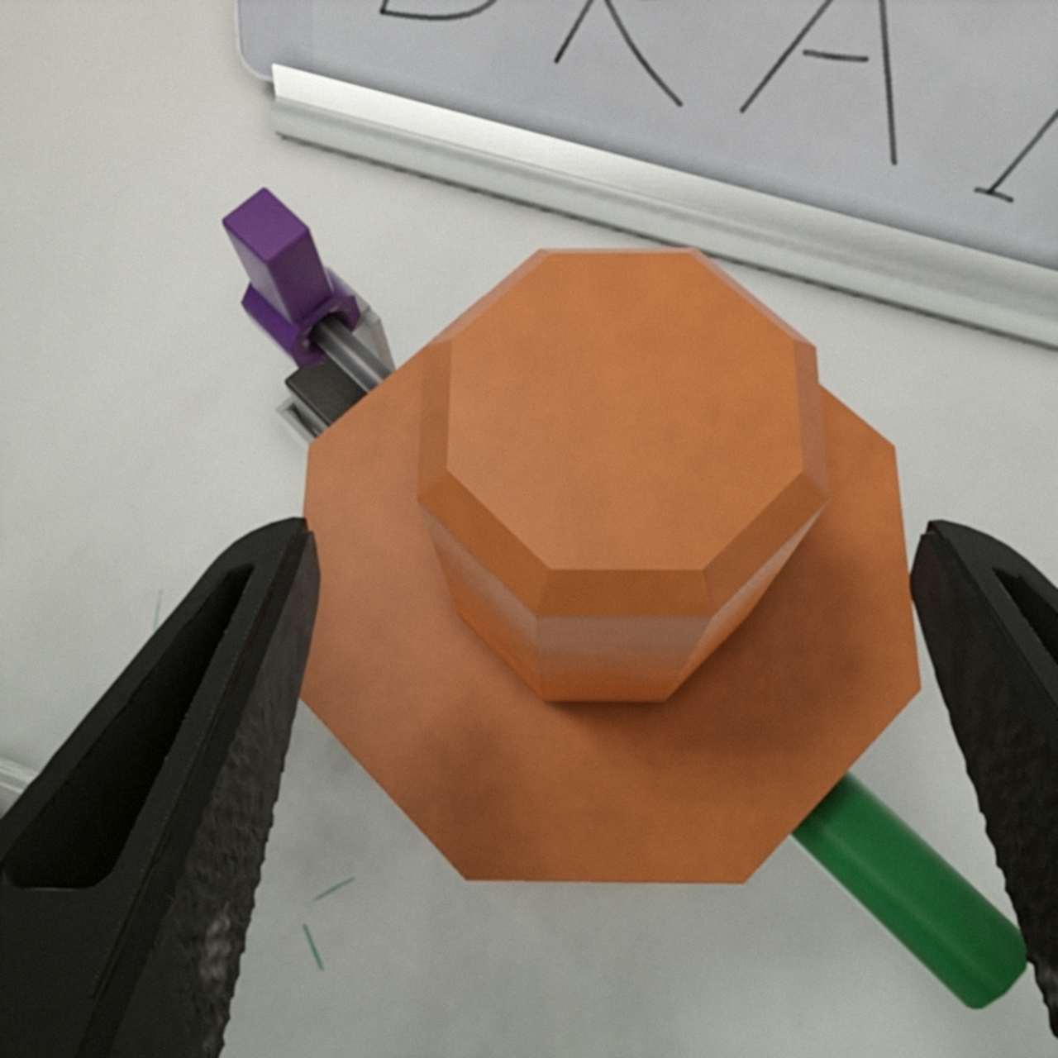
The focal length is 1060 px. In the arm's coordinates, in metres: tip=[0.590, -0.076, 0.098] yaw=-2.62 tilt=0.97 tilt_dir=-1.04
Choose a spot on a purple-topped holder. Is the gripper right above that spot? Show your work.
Purple-topped holder: pixel (258, 225)
Going straight down, the gripper lands at: (588, 708)
Gap right in the picture ≈ -0.062 m
Gap up in the picture ≈ 0.077 m
Picture right, in the arm's axes = (cos(yaw), sin(yaw)) = (cos(-2.62), sin(-2.62)) = (-0.867, -0.498)
Picture up, in the arm's axes = (-sin(yaw), cos(yaw)) = (0.498, -0.867)
Move = gap right × picture right + gap up × picture up = -0.062 × (-0.867, -0.498) + 0.077 × (0.498, -0.867) = (0.092, -0.036) m
Target = tip + move = (0.590, -0.076) + (0.092, -0.036) = (0.682, -0.112) m
Distance to move = √(0.092² + (-0.036)²) = 0.099 m
Lined up (within 0.02 m)? 0.099 ≥ 0.02, so no
